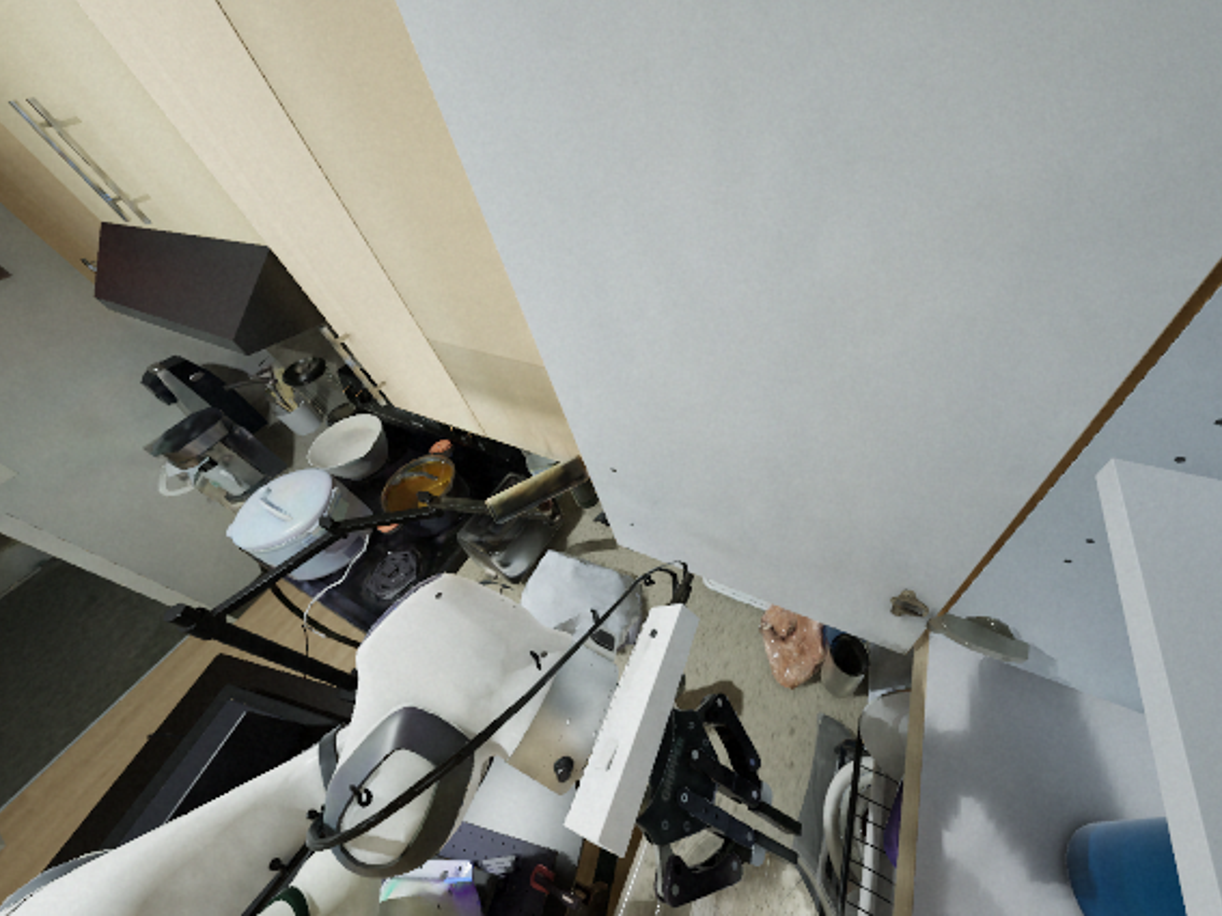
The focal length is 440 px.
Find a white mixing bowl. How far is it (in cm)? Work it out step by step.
Pixel: (341, 445)
Opposite edges: (310, 446), (387, 446)
Size in the image = 387 - 310 = 77 px
Physical size ≈ 26.7 cm
Depth = focal length * physical size / size in the image = 440 * 26.7 / 77 = 152.6 cm
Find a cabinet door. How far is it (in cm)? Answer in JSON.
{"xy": [207, 63], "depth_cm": 52.2}
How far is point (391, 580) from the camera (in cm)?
131.2
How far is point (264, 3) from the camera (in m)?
0.432
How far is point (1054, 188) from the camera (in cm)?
19.4
